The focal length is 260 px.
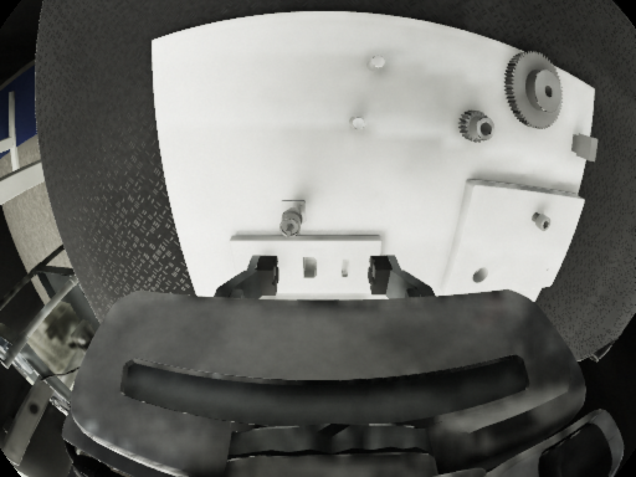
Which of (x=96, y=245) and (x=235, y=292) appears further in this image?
(x=96, y=245)

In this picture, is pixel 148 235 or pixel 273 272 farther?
pixel 148 235

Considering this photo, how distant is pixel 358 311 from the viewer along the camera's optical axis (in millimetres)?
96

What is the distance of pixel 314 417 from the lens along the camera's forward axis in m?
0.06

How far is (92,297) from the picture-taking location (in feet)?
0.84

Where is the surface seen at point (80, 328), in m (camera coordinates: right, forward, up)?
(-1.004, 0.738, -0.380)

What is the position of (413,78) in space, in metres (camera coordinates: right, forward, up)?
(0.062, 0.142, 0.104)

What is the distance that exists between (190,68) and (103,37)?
0.10 metres

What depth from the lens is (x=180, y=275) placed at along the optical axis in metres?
0.23

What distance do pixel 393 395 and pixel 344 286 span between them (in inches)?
5.74

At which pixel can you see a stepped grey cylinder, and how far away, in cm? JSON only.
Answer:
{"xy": [293, 224], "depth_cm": 16.7}

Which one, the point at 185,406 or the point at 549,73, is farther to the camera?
the point at 549,73

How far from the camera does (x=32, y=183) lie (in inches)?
20.08

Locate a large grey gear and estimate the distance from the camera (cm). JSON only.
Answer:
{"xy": [542, 90], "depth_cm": 11.7}

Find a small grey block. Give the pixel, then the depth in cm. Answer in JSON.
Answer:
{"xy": [589, 150], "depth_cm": 12.8}

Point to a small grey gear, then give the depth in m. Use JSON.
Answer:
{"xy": [478, 131], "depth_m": 0.137}

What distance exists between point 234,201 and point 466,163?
17.6 centimetres

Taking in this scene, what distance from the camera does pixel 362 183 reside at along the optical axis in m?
0.18

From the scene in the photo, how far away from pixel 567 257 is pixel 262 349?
34.9 cm

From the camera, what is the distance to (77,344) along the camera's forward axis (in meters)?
0.71

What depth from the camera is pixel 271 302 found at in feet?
0.33
